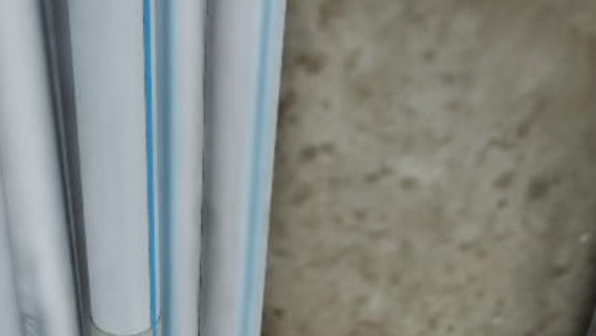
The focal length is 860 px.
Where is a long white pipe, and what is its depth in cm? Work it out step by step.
Pixel: (122, 319)
Edge pixels: (85, 220), (158, 218)
Span in pixels = sqrt((158 - 85)^2 + (220 - 218)^2) = 73 px
True span: about 1.6 cm
Depth = focal length * true span / span in pixels = 860 * 1.6 / 73 = 18.8 cm
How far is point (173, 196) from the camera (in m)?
0.20
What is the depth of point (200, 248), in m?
0.22
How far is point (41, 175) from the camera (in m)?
0.18
